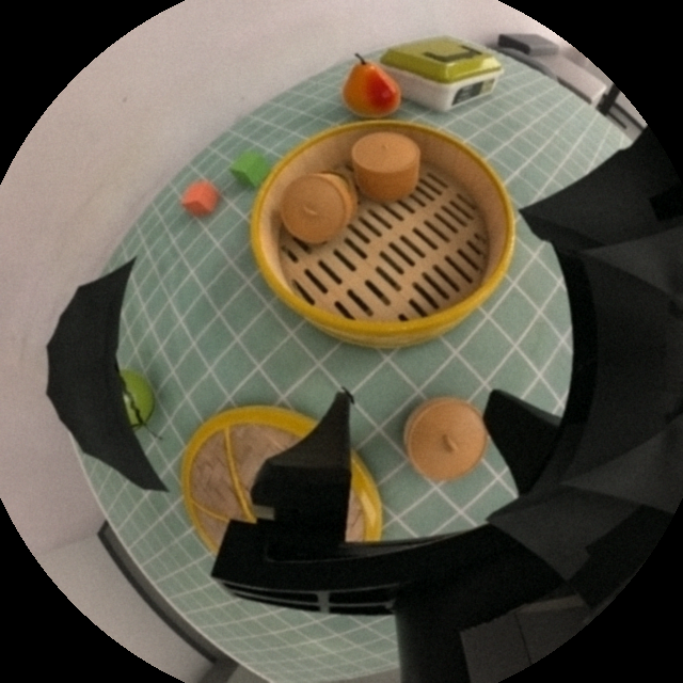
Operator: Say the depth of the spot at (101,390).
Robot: The depth is 1.1 centimeters.
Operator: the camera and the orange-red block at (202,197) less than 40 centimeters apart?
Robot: Yes
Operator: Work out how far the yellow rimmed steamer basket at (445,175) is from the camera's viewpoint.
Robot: Roughly 21.7 centimeters.
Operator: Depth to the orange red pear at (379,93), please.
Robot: The depth is 21.6 centimeters.
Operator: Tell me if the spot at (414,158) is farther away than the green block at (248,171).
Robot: No
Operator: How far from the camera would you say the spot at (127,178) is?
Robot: Estimated at 26.5 centimeters.
